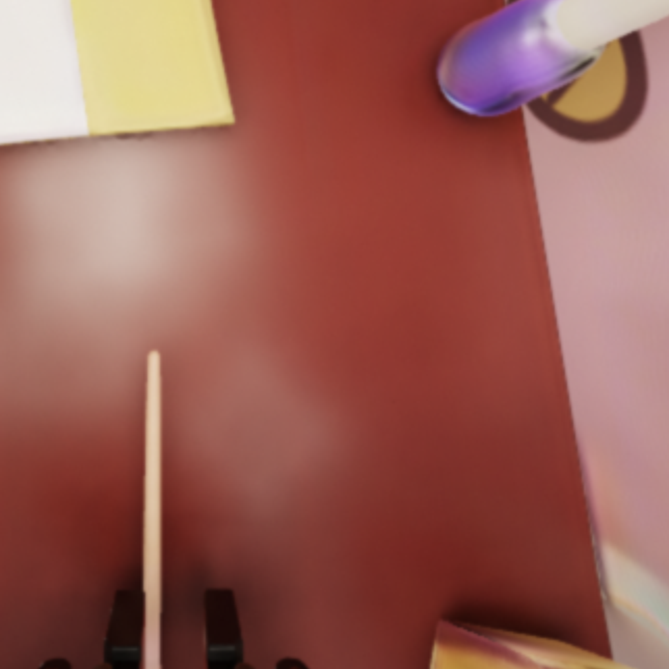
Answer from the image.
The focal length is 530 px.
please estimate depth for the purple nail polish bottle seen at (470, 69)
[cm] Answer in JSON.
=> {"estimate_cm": 16.8}
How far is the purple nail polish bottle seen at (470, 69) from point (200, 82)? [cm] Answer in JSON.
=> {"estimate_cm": 8.5}
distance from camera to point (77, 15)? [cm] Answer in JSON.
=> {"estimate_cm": 12.4}
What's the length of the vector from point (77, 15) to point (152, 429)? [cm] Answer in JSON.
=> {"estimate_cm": 12.3}
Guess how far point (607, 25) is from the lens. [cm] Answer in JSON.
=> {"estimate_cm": 14.0}
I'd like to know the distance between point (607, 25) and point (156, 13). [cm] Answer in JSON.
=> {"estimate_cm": 12.0}
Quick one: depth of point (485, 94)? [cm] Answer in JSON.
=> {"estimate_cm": 17.3}
